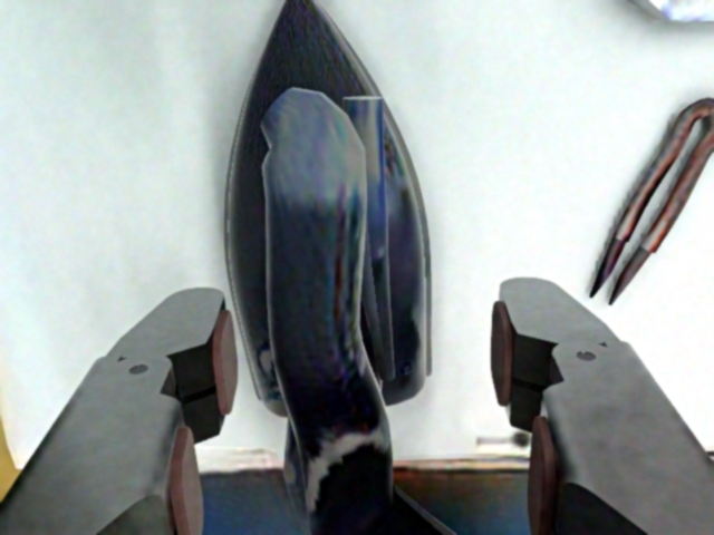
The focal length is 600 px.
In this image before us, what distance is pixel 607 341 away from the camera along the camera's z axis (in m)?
0.169

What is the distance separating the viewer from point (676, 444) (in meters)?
0.126

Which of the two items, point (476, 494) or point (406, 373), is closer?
point (406, 373)

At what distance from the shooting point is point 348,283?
18.6cm

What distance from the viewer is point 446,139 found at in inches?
11.36

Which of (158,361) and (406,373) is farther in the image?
(406,373)

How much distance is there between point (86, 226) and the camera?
0.301 metres

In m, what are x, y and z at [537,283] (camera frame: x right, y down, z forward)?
(0.064, 0.006, 0.213)

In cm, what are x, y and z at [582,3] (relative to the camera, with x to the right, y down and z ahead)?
(10.1, -11.8, 26.8)

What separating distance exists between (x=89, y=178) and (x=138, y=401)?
0.593 ft

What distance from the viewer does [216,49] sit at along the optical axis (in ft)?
0.896

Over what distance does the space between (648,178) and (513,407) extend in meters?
0.161

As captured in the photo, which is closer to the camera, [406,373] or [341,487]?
[341,487]

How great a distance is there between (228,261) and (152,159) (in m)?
0.061

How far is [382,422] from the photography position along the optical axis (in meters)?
0.211

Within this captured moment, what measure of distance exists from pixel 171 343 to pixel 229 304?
0.138m

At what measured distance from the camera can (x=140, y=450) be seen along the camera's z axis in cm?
13.0

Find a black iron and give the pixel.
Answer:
(333, 156)
